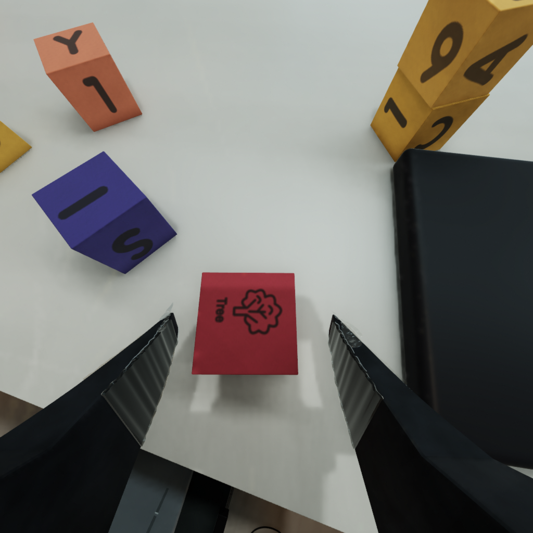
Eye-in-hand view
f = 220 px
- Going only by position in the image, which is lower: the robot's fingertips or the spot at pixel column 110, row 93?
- The robot's fingertips
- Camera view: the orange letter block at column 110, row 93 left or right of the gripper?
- Left
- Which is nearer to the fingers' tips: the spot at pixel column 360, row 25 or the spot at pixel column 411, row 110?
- The spot at pixel column 411, row 110
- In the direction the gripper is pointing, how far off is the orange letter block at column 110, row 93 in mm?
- Approximately 173 mm
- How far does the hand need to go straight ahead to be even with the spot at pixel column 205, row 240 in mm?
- Approximately 87 mm
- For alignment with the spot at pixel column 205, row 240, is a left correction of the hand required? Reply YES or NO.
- YES
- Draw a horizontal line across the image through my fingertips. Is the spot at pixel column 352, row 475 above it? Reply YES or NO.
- NO
